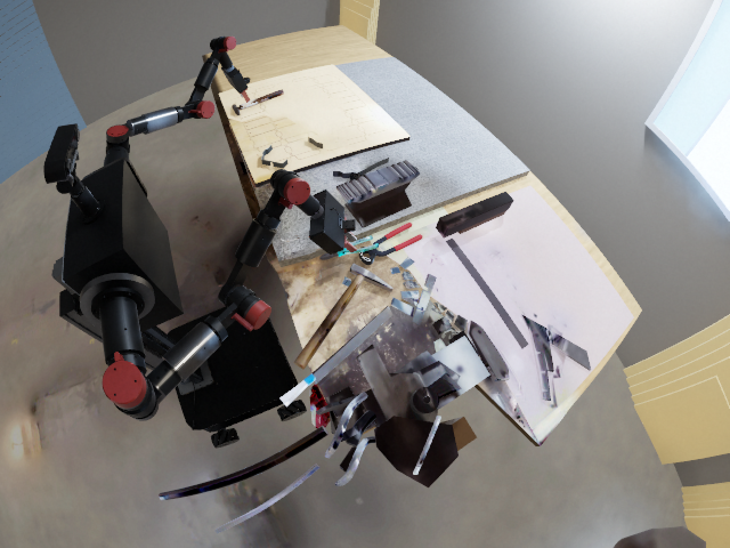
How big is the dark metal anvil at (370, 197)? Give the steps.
Physical size ≈ 22.9 cm
Endpoints: (346, 208), (415, 179)
Apparent size = √((415 - 346)² + (208 - 179)²) = 75 px
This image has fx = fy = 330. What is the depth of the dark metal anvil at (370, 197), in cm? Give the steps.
Distance from the camera = focal length · physical size / apparent size = 330 · 22.9 / 75 = 100.8 cm
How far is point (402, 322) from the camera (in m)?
0.868
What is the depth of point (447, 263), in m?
0.973
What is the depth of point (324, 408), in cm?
59.7
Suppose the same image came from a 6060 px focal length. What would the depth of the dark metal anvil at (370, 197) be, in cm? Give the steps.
Distance from the camera = focal length · physical size / apparent size = 6060 · 22.9 / 75 = 1850.3 cm
